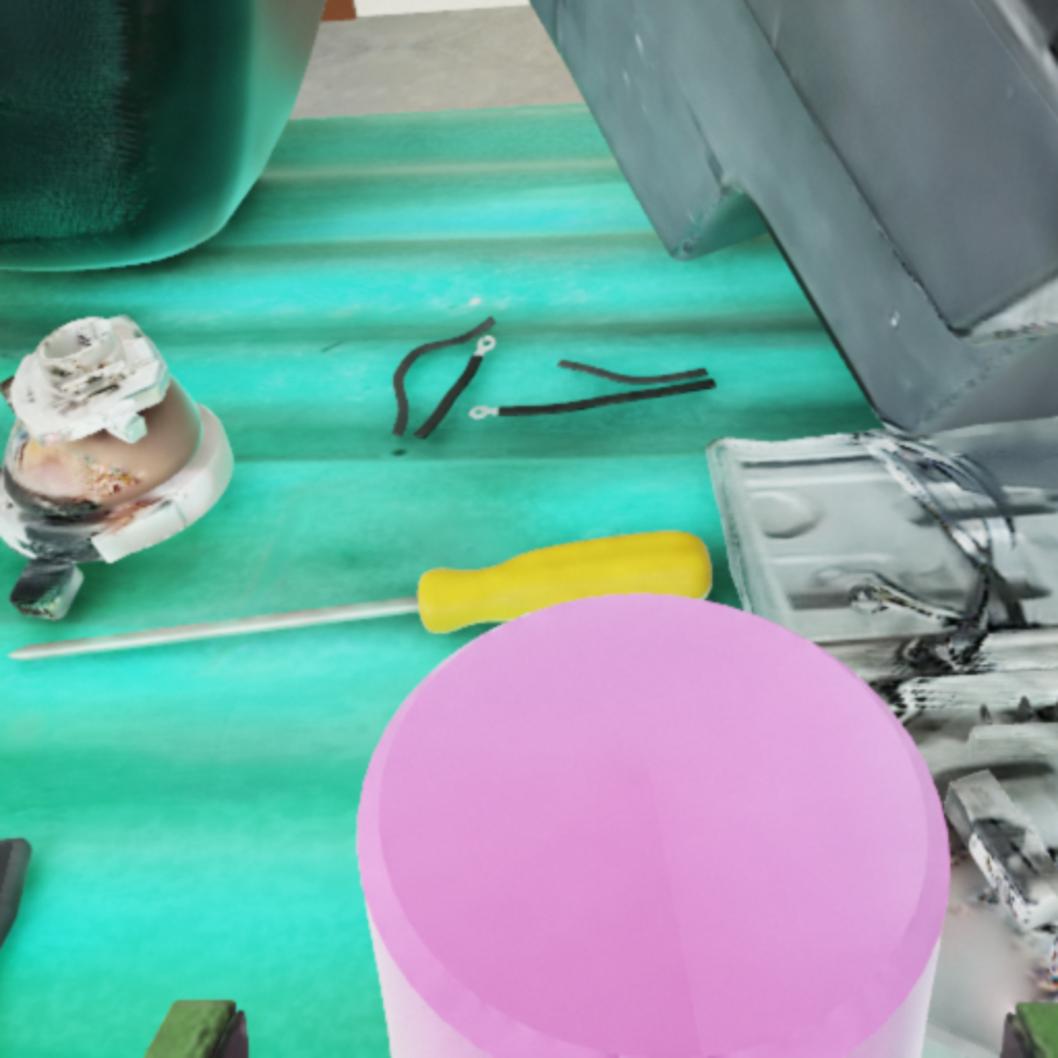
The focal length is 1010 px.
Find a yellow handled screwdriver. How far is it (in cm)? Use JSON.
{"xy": [626, 574], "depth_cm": 34.4}
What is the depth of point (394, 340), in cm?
52.6
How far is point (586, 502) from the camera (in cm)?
41.7
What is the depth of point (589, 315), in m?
0.55
